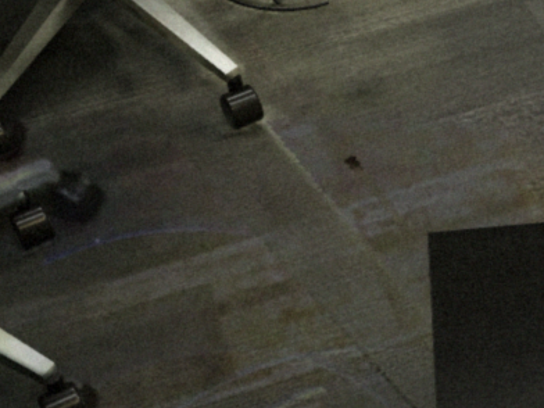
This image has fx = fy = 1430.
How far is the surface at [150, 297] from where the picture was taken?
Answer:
Maybe 2.04 m.
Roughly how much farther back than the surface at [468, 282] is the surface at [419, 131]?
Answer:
Roughly 1.51 m.
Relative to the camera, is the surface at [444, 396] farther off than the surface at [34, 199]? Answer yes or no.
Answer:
No.
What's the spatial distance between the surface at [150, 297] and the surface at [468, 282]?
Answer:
Around 1.39 m.
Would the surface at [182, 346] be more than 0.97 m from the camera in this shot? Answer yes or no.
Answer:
Yes.
